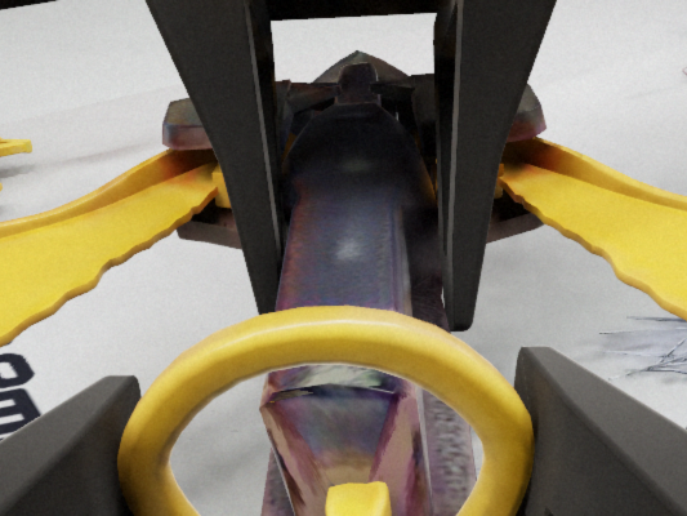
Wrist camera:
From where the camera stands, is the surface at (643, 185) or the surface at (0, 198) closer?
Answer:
the surface at (643, 185)
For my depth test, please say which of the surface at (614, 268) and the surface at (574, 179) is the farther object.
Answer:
the surface at (574, 179)
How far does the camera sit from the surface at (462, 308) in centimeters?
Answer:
approximately 16.0 cm
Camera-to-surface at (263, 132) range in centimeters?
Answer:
approximately 15.3 cm
